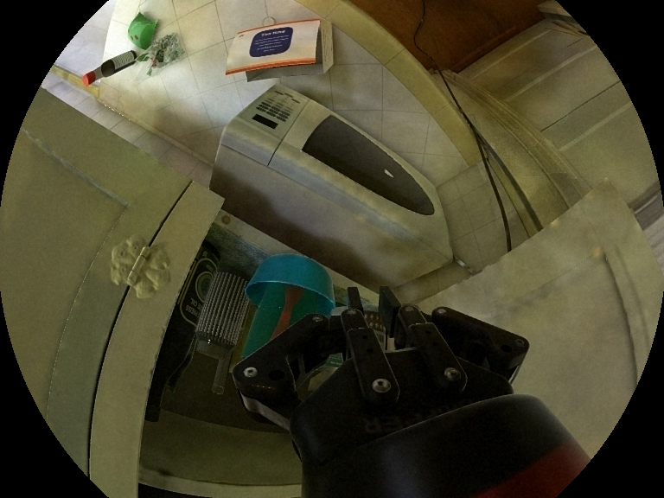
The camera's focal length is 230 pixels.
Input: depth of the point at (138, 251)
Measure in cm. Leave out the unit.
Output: 15.7
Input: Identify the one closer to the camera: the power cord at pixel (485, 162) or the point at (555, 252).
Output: point at (555, 252)
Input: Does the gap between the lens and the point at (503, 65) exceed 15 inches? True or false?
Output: True.
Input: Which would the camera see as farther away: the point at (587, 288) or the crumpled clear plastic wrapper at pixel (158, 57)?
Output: crumpled clear plastic wrapper at pixel (158, 57)
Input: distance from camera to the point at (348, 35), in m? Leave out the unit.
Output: 0.308
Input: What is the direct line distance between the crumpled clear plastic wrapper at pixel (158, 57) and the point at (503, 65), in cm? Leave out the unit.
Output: 131.3
